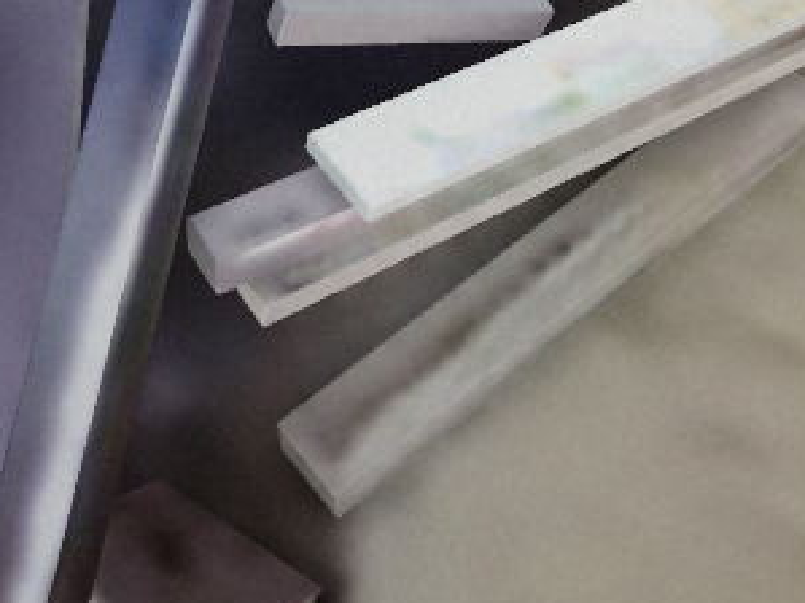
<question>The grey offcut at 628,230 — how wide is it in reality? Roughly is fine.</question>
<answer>1 inch</answer>
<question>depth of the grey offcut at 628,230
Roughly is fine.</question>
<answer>10 inches</answer>
